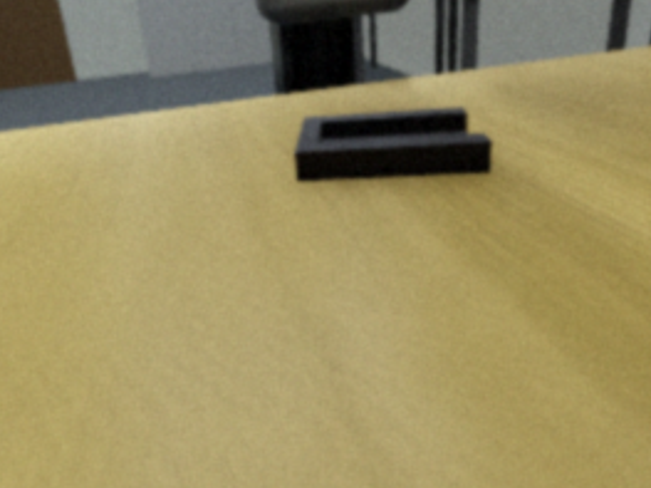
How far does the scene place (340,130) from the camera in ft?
0.847

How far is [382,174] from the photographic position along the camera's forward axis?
221mm

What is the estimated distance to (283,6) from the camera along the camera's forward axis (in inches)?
21.13

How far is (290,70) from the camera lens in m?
0.687

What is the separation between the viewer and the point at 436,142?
0.217m

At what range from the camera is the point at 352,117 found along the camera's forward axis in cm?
26.0

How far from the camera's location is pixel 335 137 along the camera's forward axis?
26.0 centimetres

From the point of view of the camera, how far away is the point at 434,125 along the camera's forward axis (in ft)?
0.841
